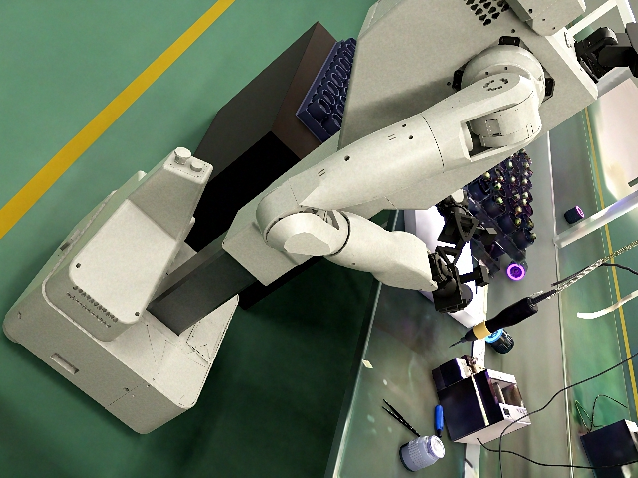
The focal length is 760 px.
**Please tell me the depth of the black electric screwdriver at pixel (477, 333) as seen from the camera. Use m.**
1.75

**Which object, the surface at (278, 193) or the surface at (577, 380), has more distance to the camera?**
surface at (577, 380)

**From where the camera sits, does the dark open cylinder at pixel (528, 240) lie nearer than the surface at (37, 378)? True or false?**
False.

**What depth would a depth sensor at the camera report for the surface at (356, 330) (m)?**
3.16

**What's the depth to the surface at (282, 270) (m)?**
1.84

